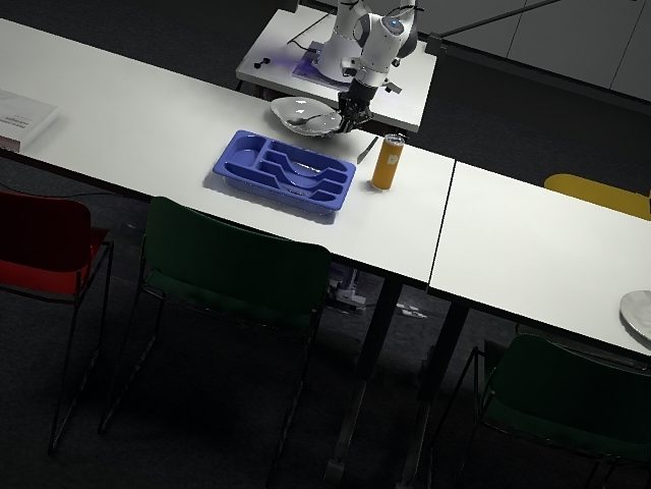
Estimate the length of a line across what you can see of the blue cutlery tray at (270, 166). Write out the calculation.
Actual span: about 34.6 cm
Edges: (221, 154), (346, 193)
Apparent span = sqrt((346 - 221)^2 + (193 - 154)^2) = 131 px
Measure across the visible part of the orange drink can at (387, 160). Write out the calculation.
Actual span: about 15.5 cm
Edges: (379, 189), (395, 135)
Apparent span = sqrt((395 - 379)^2 + (189 - 135)^2) = 56 px
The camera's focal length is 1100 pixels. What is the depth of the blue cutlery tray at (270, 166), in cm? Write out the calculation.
Distance = focal length * actual span / apparent span = 1100 * 34.6 / 131 = 290.5 cm
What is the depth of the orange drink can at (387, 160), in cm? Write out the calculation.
Distance = focal length * actual span / apparent span = 1100 * 15.5 / 56 = 304.5 cm
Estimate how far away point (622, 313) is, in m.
2.76
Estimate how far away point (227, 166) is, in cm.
287.6
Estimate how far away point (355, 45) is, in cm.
346.1
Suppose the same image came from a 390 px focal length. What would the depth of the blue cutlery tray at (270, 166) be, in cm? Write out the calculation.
Distance = focal length * actual span / apparent span = 390 * 34.6 / 131 = 103.0 cm
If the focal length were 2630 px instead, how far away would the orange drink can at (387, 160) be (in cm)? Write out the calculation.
Distance = focal length * actual span / apparent span = 2630 * 15.5 / 56 = 727.9 cm
